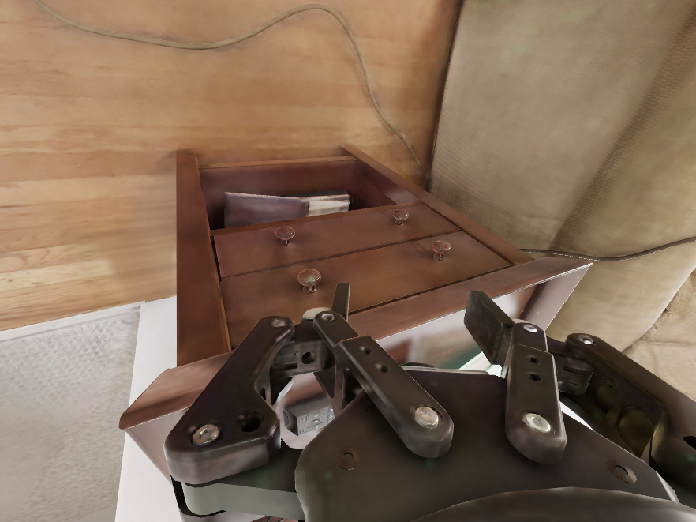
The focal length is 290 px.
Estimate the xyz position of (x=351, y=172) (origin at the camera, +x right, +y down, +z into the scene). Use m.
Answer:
(0.013, -0.236, 0.779)

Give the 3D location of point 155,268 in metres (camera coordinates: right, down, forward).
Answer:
(-0.543, 0.024, 0.837)

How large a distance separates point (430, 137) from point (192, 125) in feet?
2.326

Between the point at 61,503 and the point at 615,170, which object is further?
the point at 61,503

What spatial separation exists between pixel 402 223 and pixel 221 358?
1.102 feet

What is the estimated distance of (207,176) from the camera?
641 mm

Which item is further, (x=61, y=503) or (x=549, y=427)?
(x=61, y=503)

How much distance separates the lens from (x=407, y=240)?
43.3cm

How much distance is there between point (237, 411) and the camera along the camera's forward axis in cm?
7.0

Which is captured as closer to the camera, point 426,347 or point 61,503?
point 426,347

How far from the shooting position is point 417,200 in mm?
565

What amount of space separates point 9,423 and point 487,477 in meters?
1.435

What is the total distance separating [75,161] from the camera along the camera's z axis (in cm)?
64.0

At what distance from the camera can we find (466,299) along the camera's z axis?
0.292m

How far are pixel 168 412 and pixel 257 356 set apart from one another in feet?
0.486

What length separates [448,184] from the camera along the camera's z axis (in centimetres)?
91.3

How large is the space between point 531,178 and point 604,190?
0.559ft

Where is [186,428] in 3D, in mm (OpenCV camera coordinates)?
(-36, 38, 65)

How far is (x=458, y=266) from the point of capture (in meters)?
0.385

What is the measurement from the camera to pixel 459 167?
85.6 cm

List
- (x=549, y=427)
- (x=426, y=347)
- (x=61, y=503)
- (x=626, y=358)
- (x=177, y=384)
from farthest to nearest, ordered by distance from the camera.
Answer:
(x=61, y=503)
(x=426, y=347)
(x=177, y=384)
(x=626, y=358)
(x=549, y=427)

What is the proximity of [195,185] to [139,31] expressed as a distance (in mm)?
325

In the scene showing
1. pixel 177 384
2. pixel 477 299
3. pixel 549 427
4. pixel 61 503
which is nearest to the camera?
pixel 549 427
